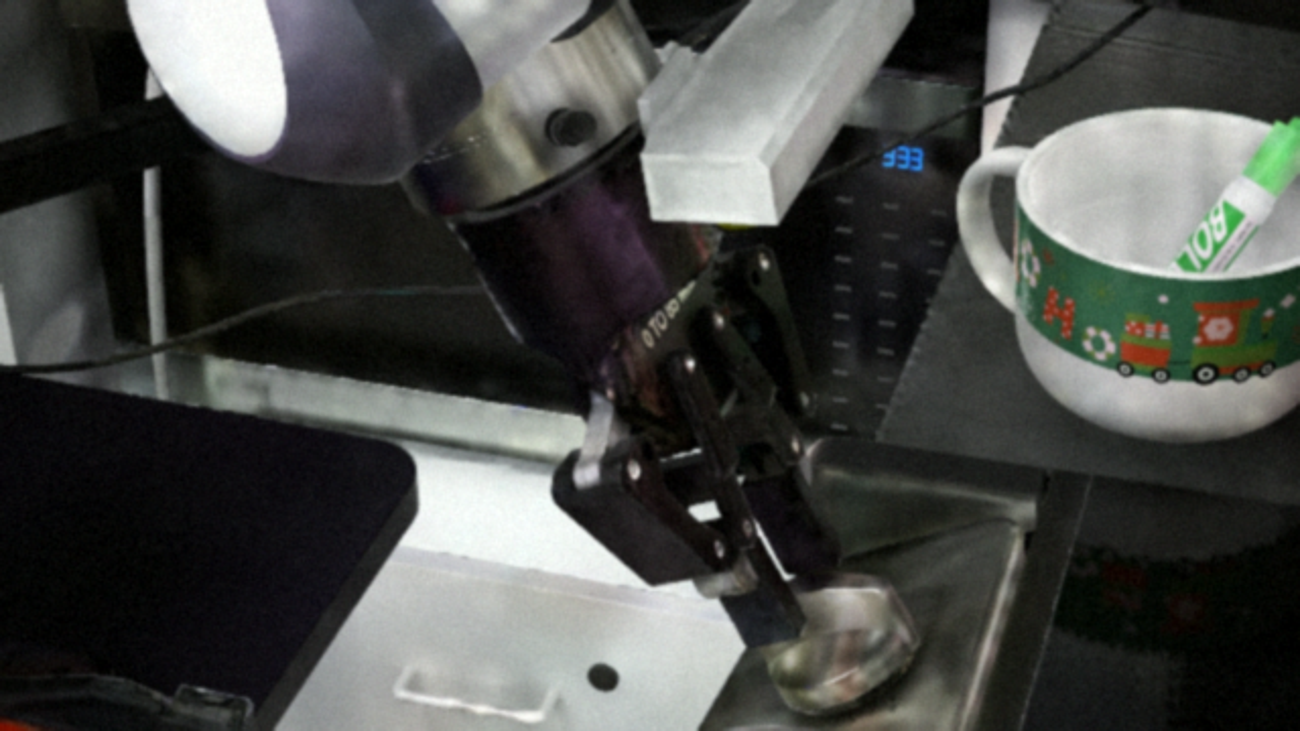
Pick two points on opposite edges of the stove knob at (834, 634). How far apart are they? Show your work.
Physical size ≈ 4.4 cm
Edges: (805, 576), (864, 694)
Size in the image = sqrt((864 - 805)^2 + (694 - 576)^2) = 132 px
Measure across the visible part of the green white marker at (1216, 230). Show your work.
Physical size ≈ 1.8 cm
Edges: (1202, 219), (1242, 249)
Size in the image = sqrt((1242 - 1202)^2 + (249 - 219)^2) = 50 px
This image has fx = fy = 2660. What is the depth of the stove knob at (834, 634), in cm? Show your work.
Depth = focal length * physical size / size in the image = 2660 * 4.4 / 132 = 88.7 cm
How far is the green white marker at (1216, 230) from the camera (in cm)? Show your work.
Depth = focal length * physical size / size in the image = 2660 * 1.8 / 50 = 95.8 cm
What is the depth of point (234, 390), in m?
1.853
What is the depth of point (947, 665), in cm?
87.1
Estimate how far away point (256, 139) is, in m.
0.651
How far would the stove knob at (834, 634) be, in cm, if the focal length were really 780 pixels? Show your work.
Depth = focal length * physical size / size in the image = 780 * 4.4 / 132 = 26.0 cm
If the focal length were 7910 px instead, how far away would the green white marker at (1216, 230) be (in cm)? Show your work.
Depth = focal length * physical size / size in the image = 7910 * 1.8 / 50 = 284.8 cm
